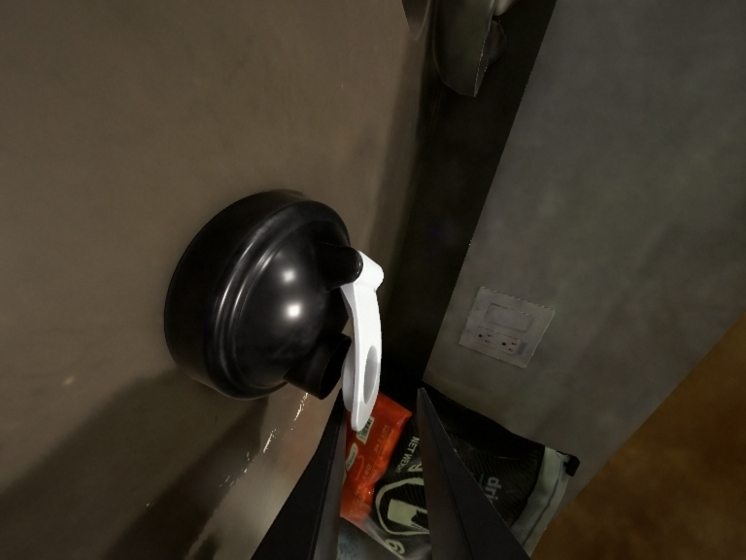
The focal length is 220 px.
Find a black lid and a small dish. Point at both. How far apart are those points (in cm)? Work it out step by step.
Black lid: at (234, 280), depth ≈ 6.5 cm
Small dish: at (466, 62), depth ≈ 19.8 cm
Offset in the image plane ≈ 23.6 cm
Depth offset = 19.8 − 6.5 = 13.3 cm
Straight-line distance = √(offset in the image plane² + depth offset²) = √(23.6² + 13.3²) = 27.1 cm
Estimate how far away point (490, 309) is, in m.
0.37
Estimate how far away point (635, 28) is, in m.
0.24
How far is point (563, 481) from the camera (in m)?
0.30
